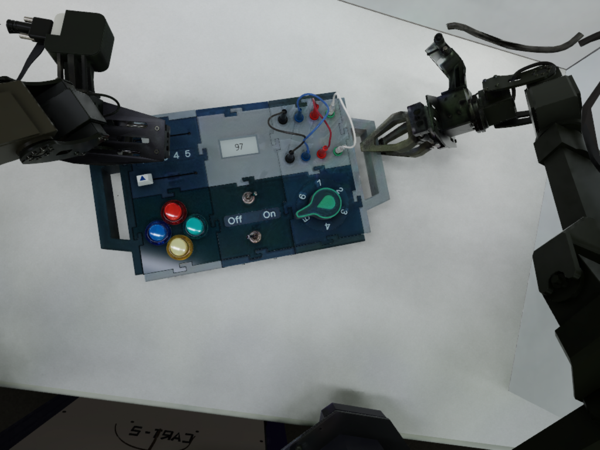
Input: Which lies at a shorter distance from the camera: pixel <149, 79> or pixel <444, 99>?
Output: Weighing pixel <149, 79> against pixel <444, 99> for camera distance, the nearer is pixel <444, 99>.
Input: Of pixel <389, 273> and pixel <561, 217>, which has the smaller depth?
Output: In the depth comparison of pixel <389, 273> and pixel <561, 217>, the closer one is pixel <561, 217>.
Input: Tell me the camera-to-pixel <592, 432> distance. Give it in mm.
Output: In this image, the depth of pixel <592, 432> is roughly 204 millimeters.
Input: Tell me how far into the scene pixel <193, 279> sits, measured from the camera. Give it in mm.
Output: The camera sees pixel <193, 279> at a depth of 570 millimeters.
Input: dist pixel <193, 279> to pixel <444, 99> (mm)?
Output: Pixel <193, 279> and pixel <444, 99> sit about 435 millimeters from each other.
